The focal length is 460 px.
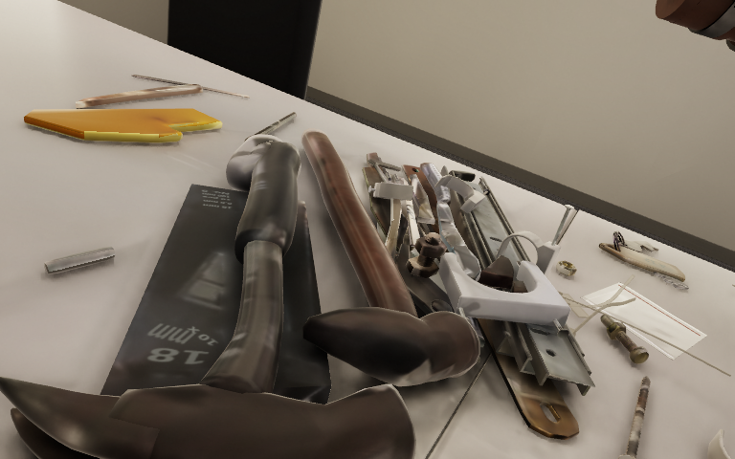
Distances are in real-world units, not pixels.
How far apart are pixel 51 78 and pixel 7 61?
0.061 metres

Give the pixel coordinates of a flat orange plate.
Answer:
(97, 123)

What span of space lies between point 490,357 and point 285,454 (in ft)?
0.436

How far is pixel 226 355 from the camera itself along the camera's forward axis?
0.154 metres

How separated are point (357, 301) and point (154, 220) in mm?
131

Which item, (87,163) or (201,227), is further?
(87,163)

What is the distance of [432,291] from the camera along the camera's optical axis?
251 millimetres

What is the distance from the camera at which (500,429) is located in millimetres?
191

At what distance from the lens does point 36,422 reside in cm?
12.7

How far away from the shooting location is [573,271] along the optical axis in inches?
12.94

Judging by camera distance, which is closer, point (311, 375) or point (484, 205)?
point (311, 375)

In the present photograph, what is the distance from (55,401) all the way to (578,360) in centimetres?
21.0

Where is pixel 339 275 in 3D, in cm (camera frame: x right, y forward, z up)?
(-1.6, 26.6, -2.7)

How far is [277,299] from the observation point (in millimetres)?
181

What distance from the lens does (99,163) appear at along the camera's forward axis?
1.048 ft

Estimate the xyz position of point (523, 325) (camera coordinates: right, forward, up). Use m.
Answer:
(0.080, 0.237, -0.050)

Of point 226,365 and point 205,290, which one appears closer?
point 226,365

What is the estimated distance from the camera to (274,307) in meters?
0.177
